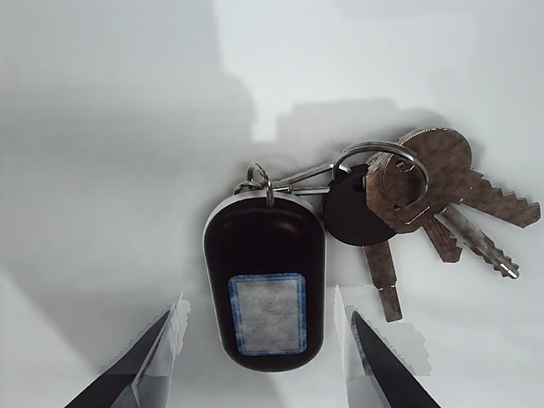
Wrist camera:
What distance is the point at x=127, y=76 from the camera at?

0.092 meters.

The point at x=112, y=156 is how far from the camera?

0.103 meters.

Which object lies further away from the lens, the point at x=39, y=27 or the point at x=443, y=229?

The point at x=443, y=229.

